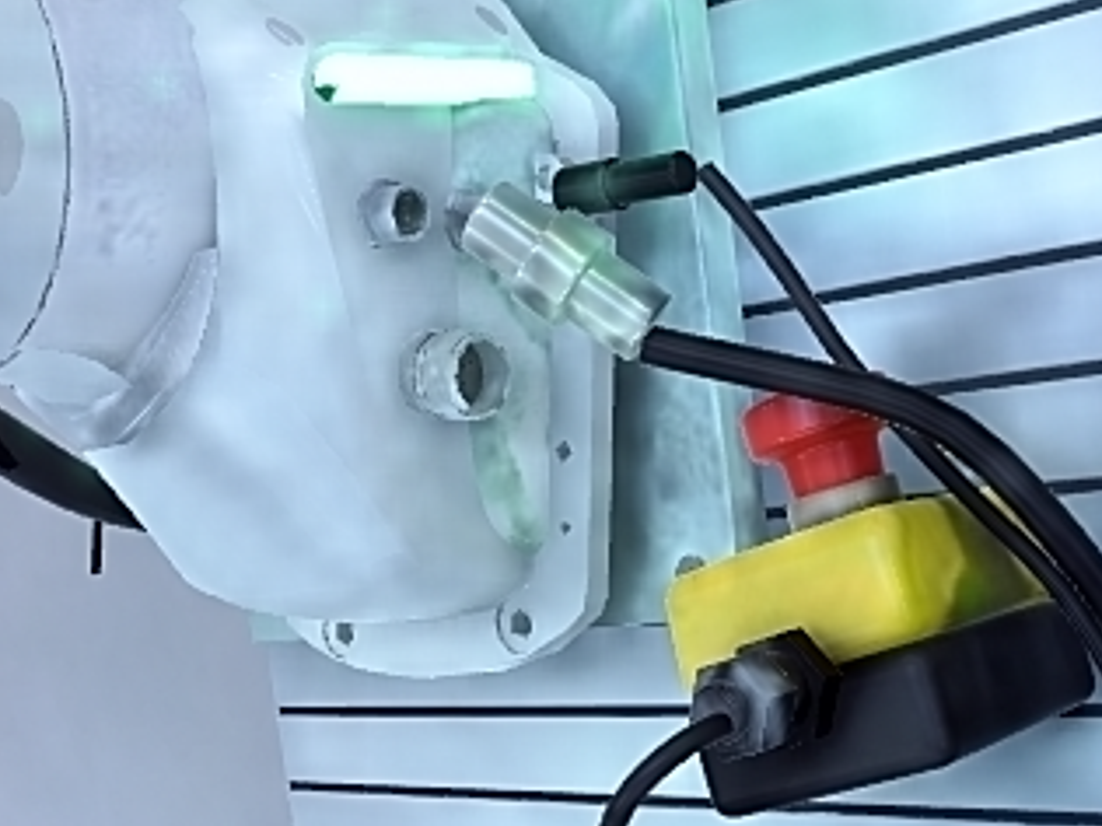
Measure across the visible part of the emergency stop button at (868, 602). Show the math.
True size ≈ 9.5 cm
Edge pixels: (820, 403), (911, 776)
Size in pixels = √((911 - 820)² + (776 - 403)²) = 384 px
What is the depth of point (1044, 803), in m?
0.415
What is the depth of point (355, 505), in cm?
39.8
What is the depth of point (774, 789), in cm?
35.6
